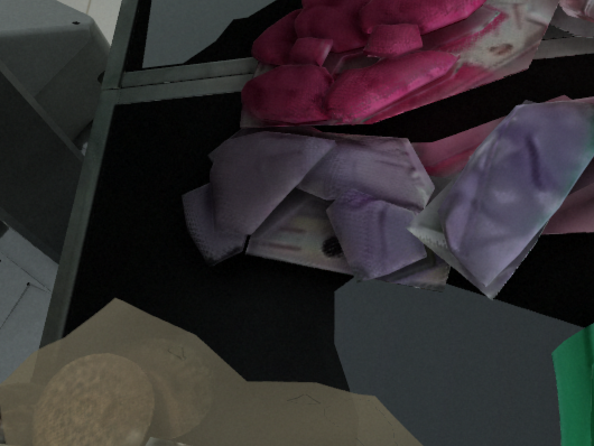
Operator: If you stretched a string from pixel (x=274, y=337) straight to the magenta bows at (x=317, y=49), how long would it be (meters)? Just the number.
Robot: 0.122
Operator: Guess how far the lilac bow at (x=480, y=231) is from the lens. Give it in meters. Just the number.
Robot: 0.200
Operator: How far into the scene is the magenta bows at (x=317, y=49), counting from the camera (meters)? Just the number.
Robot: 0.266
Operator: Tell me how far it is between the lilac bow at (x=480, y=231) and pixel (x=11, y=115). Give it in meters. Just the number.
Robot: 0.600
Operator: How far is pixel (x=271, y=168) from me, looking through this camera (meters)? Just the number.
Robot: 0.243
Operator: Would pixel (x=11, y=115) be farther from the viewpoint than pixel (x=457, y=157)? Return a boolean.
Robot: True
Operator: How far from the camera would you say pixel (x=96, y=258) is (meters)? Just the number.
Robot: 0.269
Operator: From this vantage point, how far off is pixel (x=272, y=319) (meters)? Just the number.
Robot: 0.238
